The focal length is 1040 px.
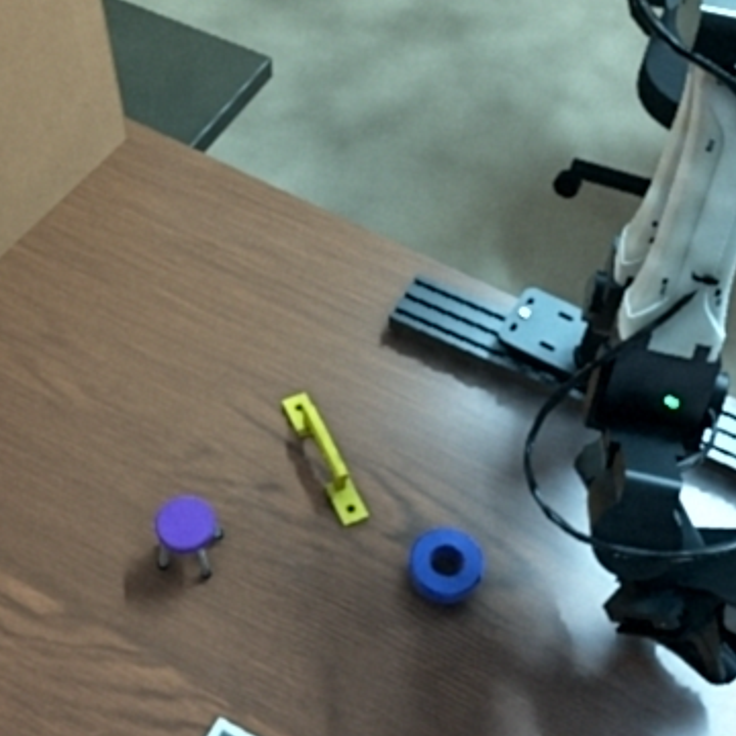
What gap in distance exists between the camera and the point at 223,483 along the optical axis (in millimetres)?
889

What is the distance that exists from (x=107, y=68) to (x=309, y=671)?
2.049ft

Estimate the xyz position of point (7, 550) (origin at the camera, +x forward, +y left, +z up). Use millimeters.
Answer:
(844, 294, -149)

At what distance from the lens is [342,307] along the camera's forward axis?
3.307 feet

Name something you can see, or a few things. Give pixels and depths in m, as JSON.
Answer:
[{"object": "stool", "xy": [189, 524], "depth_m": 0.807}, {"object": "thick blue ring", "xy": [450, 538], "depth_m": 0.840}, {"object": "grab rail", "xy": [305, 426], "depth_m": 0.910}]

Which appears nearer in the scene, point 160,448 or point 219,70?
point 160,448

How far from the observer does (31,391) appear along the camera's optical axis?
0.94m

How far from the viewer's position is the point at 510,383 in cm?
96.4

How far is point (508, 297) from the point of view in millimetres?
1025

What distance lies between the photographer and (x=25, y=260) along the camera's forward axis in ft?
3.36

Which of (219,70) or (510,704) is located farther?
(219,70)

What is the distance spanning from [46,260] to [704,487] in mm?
656

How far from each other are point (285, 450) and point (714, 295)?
1.343ft

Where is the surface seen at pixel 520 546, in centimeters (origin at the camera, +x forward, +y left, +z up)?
(86.6, -12.8, -15.1)

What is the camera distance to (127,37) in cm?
124.1

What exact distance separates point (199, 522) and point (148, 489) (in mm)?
94

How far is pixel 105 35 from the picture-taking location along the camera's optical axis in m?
1.02

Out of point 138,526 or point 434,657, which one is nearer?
point 434,657
